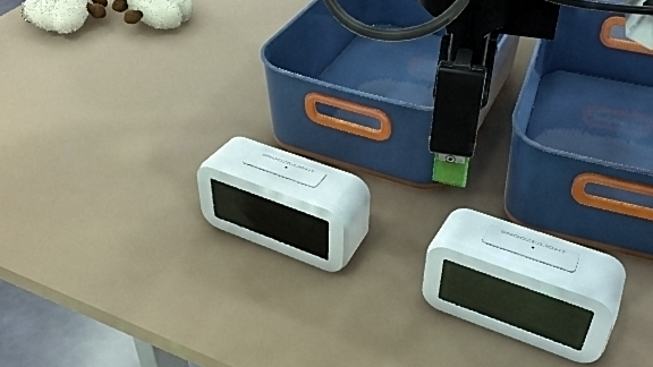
The width of the white digital clock at (331, 225) is 8.0 cm.
The estimated length of the white digital clock at (331, 225) is 14.4 cm.
Out of the white plush toy at (171, 8) and the white digital clock at (331, 225), closest to the camera is the white digital clock.
